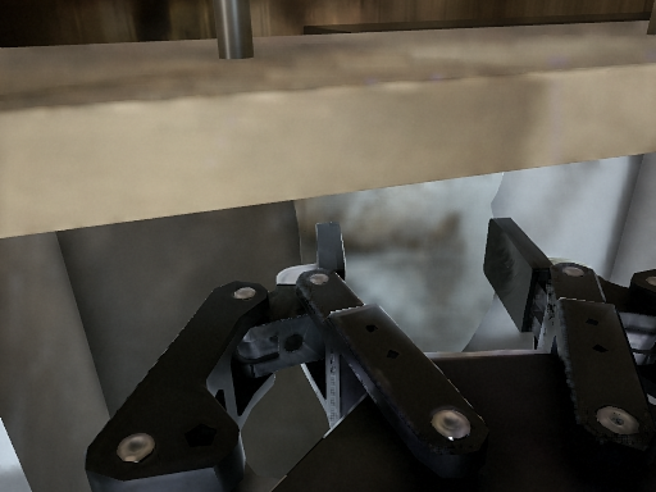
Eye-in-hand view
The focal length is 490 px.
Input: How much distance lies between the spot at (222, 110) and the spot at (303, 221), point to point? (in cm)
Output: Roughly 10.7 cm in a straight line.
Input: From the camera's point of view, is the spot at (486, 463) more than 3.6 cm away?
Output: Yes
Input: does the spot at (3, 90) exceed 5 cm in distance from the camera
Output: Yes
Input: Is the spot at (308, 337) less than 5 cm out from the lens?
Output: No
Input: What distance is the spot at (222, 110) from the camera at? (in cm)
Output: It's about 7.3 cm away.
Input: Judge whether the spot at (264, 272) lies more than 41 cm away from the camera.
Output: No
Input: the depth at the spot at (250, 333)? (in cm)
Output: About 11.7 cm from the camera.
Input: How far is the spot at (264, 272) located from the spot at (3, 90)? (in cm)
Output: My estimate is 12.2 cm.
